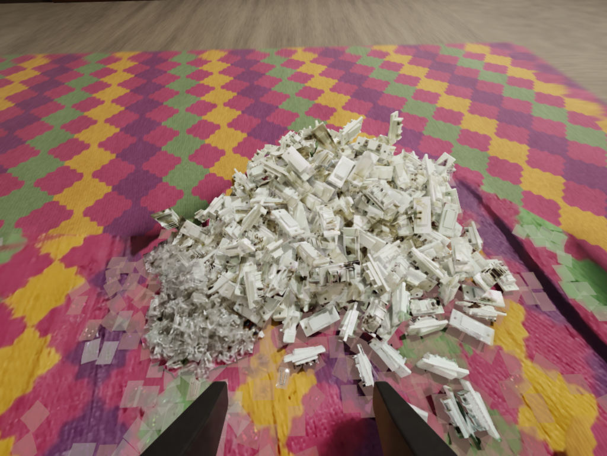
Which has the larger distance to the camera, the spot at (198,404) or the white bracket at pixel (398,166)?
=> white bracket at pixel (398,166)
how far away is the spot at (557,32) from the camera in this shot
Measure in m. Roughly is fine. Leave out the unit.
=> 0.94
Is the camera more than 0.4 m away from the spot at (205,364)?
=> No
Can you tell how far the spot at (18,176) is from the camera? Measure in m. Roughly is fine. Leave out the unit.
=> 0.51
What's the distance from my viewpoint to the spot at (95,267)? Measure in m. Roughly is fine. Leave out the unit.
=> 0.38
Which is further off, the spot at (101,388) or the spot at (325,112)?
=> spot at (325,112)
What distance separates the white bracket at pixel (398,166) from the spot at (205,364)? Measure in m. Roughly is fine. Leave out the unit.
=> 0.41
